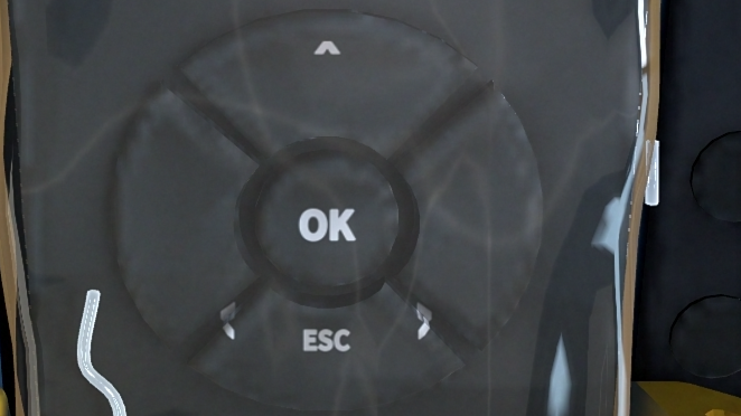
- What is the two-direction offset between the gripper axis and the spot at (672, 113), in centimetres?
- 3.4 centimetres right, 3.1 centimetres up
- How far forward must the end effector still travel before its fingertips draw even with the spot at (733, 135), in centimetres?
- 0.6 centimetres
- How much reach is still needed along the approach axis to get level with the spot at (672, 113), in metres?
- 0.007 metres
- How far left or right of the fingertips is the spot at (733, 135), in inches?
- 1.6 inches right
